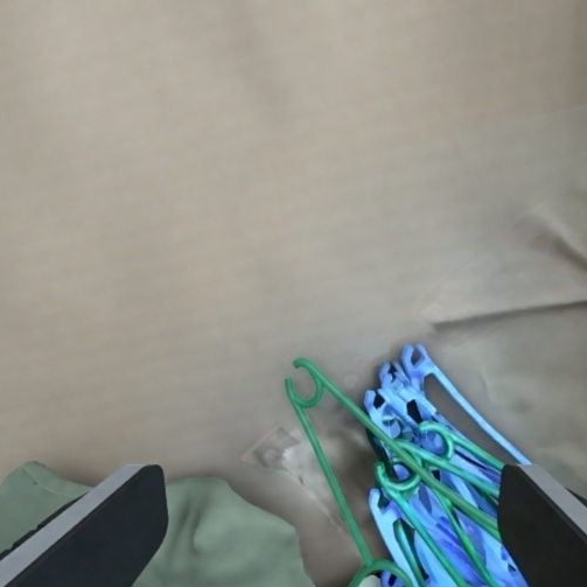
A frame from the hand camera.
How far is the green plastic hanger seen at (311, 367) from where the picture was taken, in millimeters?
236 millimeters, roughly.
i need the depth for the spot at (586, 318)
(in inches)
About 8.6 inches from the camera.
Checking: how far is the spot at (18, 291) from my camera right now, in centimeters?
Roughly 34.8 centimeters.
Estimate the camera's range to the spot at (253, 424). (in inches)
Somewhere near 11.4 inches.
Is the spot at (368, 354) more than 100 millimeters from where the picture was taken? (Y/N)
Y
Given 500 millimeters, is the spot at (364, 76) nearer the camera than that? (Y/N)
Y
